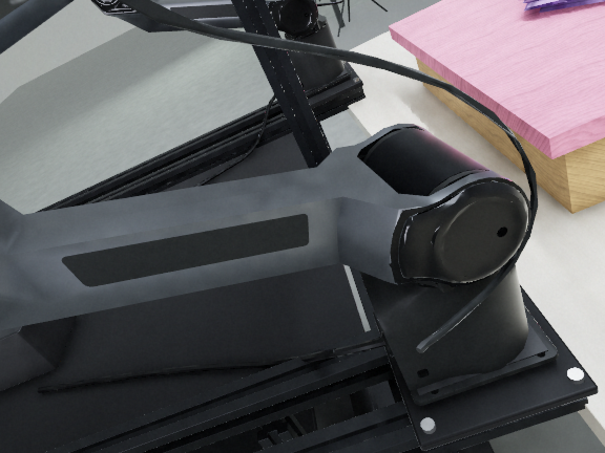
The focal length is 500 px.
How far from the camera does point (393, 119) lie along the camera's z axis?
0.736 metres

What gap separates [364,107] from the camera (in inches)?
31.64

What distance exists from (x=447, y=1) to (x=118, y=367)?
65.1 cm

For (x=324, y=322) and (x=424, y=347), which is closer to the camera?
(x=424, y=347)

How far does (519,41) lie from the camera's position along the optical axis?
1.761 feet

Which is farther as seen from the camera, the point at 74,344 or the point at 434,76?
the point at 434,76

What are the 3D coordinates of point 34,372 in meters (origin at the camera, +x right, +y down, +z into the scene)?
(-0.319, 0.174, 0.583)

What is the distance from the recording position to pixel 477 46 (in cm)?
56.8

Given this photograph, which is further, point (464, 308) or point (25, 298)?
point (464, 308)

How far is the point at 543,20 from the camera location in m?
0.552

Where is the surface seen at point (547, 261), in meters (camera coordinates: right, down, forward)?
(0.206, 0.030, 0.432)

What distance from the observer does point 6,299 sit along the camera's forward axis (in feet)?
0.713

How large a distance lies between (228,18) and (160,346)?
0.512 m

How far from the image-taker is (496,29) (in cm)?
58.2

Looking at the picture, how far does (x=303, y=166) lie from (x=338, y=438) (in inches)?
17.63

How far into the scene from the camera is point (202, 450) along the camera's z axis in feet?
2.264

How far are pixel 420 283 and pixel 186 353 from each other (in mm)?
311

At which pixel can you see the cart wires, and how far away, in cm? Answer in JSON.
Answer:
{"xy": [277, 362], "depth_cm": 44.7}
